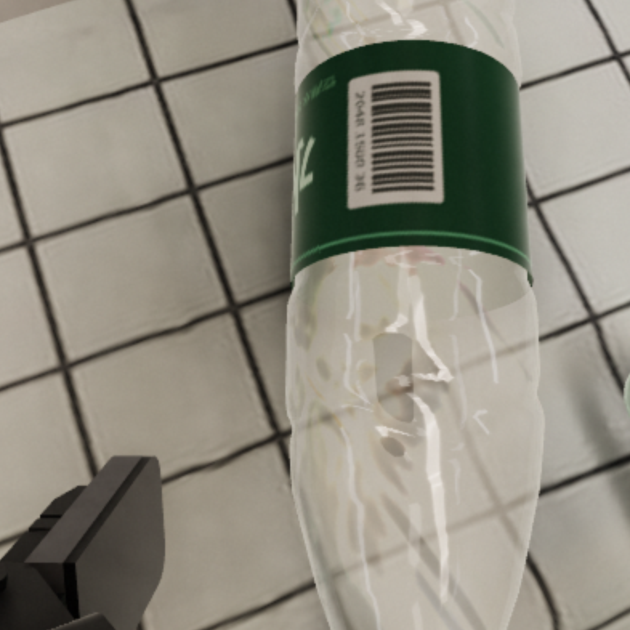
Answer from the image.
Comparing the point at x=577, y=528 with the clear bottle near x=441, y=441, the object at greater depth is the point at x=577, y=528.
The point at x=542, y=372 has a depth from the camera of 24.5 centimetres.
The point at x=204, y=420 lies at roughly 23.5 centimetres from the camera.
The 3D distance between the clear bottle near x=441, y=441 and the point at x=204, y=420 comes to 8.0 centimetres.
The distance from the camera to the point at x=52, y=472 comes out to 22.9 centimetres.
